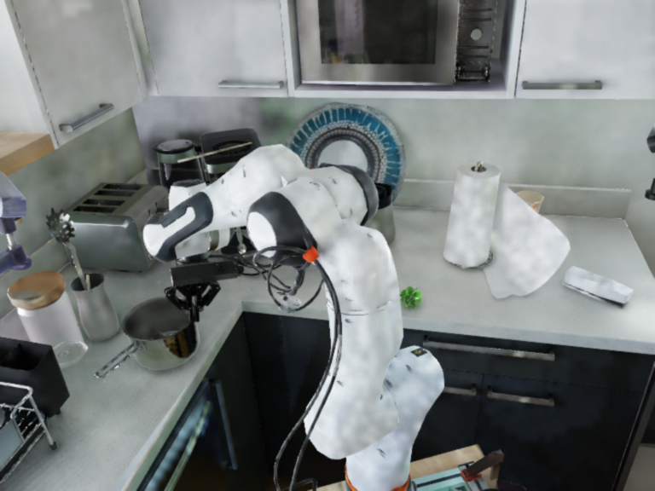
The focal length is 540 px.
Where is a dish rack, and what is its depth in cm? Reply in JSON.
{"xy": [16, 435], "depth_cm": 99.9}
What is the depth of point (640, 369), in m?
1.354
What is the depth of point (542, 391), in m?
1.460
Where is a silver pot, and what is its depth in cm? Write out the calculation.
Pixel: (155, 309)
Endpoints: (139, 303), (148, 368)
Apparent size = √((148 − 139)² + (368 − 303)²) = 66 px
Real size ≈ 16.5 cm
Depth = focal length × real size ÷ apparent size = 540 × 16.5 ÷ 66 = 135.0 cm
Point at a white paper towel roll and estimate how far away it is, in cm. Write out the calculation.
Pixel: (518, 241)
Endpoints: (453, 195), (542, 284)
Apparent size = √((542 − 453)² + (284 − 195)²) = 126 px
Real size ≈ 34.0 cm
Depth = focal length × real size ÷ apparent size = 540 × 34.0 ÷ 126 = 145.7 cm
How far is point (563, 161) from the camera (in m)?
1.762
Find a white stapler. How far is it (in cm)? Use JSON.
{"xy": [584, 281], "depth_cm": 143.9}
